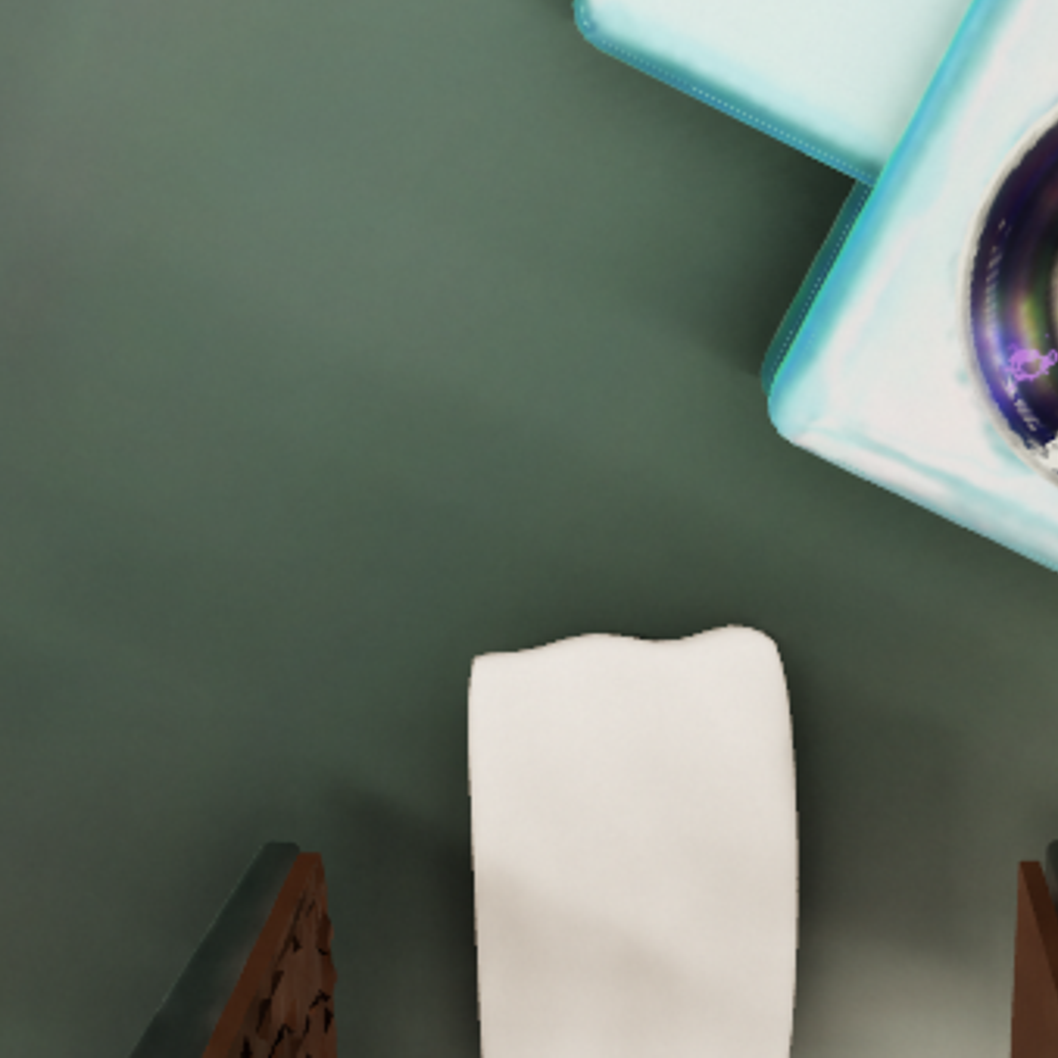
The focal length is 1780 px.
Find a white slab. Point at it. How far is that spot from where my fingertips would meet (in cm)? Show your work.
Where the fingertips would meet: at (675, 962), depth ≈ 17.7 cm
White slab: at (600, 934), depth ≈ 19.3 cm
Ahead = object depth - fingertip depth = 19.3 - 17.7 = 1.6 cm
Right of the fingertips ≈ -0.9 cm
Down from the fingertips ≈ 0.2 cm
Distance = √(ahead² + right² + down²) = √(1.6² + (-0.9)² + 0.2²) = 1.8 cm
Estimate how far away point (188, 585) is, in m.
0.186
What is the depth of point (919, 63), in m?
0.150
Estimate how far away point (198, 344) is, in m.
0.179
